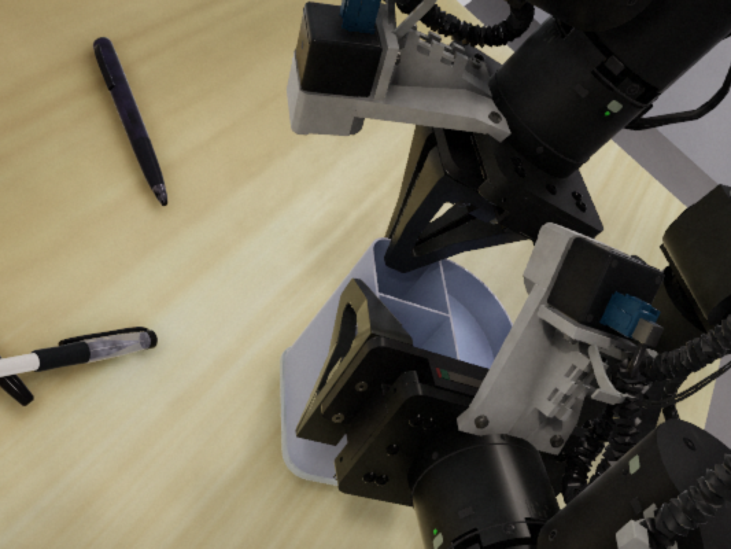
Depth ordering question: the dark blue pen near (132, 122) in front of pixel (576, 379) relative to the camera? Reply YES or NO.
NO
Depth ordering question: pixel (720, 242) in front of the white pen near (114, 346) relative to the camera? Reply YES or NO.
NO
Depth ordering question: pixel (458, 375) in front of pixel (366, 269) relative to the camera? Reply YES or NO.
YES
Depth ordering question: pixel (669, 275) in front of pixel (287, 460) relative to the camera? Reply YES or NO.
NO
